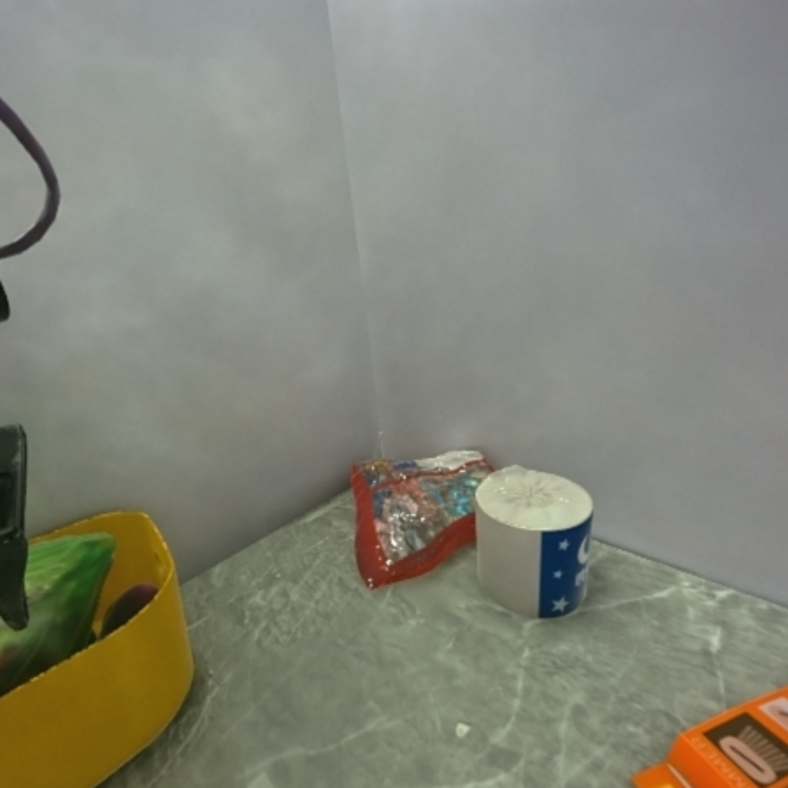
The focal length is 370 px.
Along the camera's viewing axis, the toilet paper roll located at (516, 508) is 34.0 centimeters out.
The span of the toilet paper roll located at (516, 508) along its longest direction is 14.1 centimeters.
